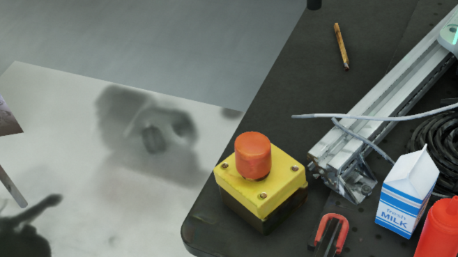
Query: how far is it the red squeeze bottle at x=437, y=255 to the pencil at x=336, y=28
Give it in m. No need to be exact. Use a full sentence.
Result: Taking depth into account, the red squeeze bottle at x=437, y=255 and the pencil at x=336, y=28 are 0.41 m apart.
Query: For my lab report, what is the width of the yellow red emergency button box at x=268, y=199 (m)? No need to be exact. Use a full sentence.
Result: From the image, the width of the yellow red emergency button box at x=268, y=199 is estimated at 0.10 m.
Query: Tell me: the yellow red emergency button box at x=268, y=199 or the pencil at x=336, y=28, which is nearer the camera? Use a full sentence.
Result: Of the yellow red emergency button box at x=268, y=199 and the pencil at x=336, y=28, the lower depth value goes to the yellow red emergency button box.
